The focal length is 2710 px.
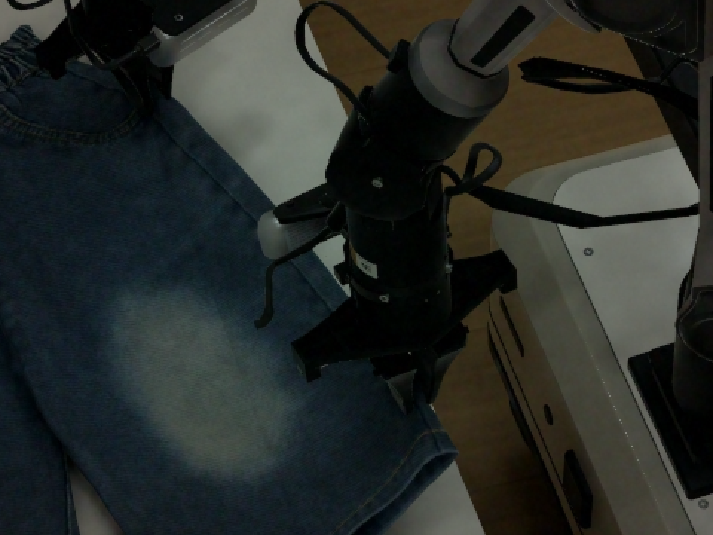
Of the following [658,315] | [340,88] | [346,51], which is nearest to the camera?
[340,88]

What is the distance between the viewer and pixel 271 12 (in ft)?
6.552

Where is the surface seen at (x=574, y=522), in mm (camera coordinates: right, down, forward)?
(184, 216, 2296)

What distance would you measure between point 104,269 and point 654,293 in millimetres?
575

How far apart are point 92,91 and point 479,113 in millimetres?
550

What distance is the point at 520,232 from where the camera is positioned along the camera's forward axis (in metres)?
2.292

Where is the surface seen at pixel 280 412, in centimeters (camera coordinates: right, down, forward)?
(-5.0, 9.4, 176.8)

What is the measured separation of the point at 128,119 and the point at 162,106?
0.032 metres

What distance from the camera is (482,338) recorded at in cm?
271.5

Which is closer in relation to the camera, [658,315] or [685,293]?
[685,293]

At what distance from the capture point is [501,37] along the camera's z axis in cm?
139.5

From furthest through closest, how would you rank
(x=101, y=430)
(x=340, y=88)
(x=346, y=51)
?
(x=346, y=51), (x=101, y=430), (x=340, y=88)

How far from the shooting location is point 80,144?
1.900 meters

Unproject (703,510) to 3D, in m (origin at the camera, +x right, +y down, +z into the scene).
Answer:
(0.270, 0.189, 2.111)

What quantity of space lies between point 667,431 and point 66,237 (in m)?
0.454

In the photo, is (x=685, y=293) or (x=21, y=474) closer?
(x=685, y=293)

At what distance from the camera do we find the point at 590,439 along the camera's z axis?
2182 mm

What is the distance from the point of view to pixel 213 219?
1855mm

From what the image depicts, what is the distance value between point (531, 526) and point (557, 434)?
330mm

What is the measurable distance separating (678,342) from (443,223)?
0.157 metres

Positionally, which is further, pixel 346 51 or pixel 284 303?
pixel 346 51

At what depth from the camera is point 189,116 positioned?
6.228 feet

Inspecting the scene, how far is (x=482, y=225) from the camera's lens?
280.0 centimetres
